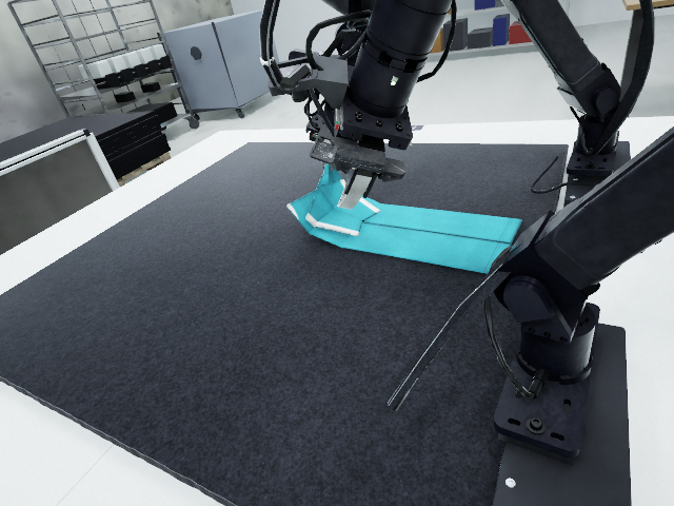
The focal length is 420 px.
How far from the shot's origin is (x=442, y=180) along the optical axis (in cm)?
93.4

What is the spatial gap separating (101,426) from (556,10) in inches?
34.45

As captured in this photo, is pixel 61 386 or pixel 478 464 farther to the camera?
pixel 61 386

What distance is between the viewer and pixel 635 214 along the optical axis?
29.0 cm

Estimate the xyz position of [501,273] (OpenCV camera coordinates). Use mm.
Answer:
(146, 18, 372)

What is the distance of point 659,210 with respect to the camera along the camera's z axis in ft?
0.919

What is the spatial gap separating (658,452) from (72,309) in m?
0.885

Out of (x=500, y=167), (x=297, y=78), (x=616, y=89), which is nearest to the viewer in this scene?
(x=297, y=78)

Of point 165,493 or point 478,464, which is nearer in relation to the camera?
point 478,464

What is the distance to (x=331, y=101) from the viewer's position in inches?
14.79

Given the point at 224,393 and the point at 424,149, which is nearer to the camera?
the point at 224,393

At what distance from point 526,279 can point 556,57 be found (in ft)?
1.666

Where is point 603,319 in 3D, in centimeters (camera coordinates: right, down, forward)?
(35.4, 8.9, 55.6)

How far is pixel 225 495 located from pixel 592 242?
414 millimetres

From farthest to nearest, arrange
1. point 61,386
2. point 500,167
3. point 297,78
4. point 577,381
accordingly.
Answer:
1. point 500,167
2. point 61,386
3. point 577,381
4. point 297,78

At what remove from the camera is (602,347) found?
470 millimetres

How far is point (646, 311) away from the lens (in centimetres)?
55.5

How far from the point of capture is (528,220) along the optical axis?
2.433 ft

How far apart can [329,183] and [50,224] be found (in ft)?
4.862

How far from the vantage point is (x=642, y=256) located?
0.644 m

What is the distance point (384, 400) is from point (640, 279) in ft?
1.381

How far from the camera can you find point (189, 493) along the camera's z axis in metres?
0.460

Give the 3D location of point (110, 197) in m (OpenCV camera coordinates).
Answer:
(-0.708, -0.172, 1.306)
